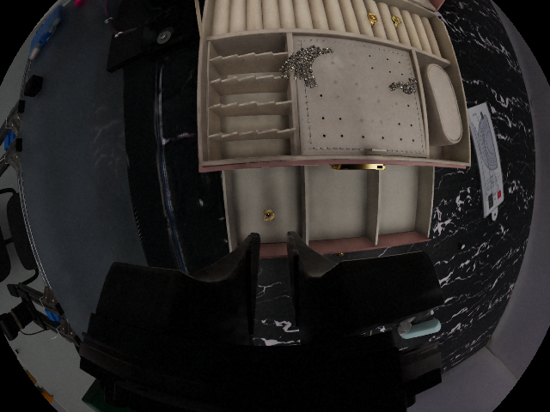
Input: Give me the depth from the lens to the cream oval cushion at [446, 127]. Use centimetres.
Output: Approximately 11.9 cm.
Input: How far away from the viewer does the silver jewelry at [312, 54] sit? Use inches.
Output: 4.6 in or so.
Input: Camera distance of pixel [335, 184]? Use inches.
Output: 8.1 in.
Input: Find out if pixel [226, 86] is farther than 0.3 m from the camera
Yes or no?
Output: no
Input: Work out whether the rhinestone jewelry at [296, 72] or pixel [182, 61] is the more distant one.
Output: The farther one is pixel [182, 61].
